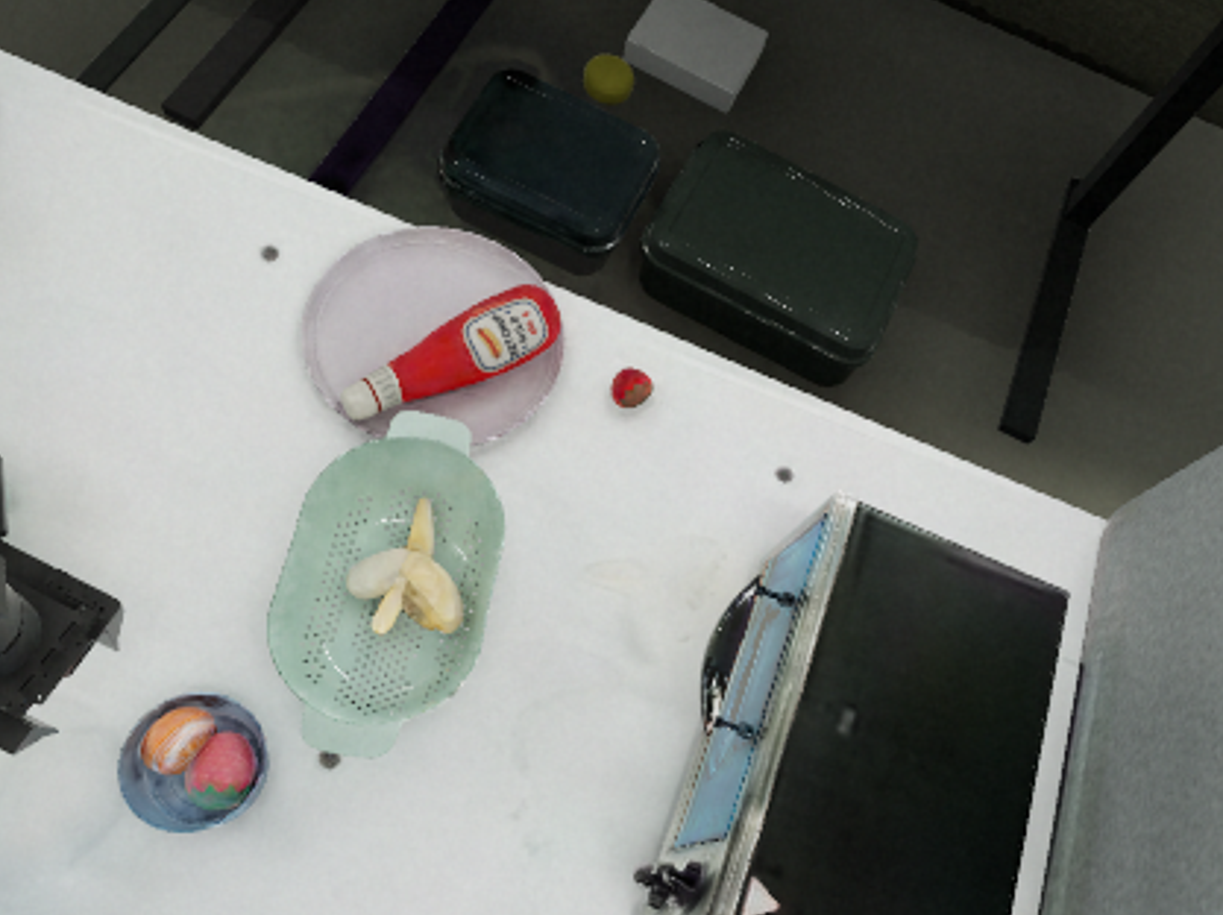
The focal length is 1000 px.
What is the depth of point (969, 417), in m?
1.90
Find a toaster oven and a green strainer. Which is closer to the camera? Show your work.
Toaster oven: at (819, 693), depth ≈ 79.0 cm
Green strainer: at (429, 441), depth ≈ 91.4 cm
Depths: 79.0 < 91.4
Answer: toaster oven
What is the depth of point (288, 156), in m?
1.78
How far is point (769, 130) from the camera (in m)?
2.06
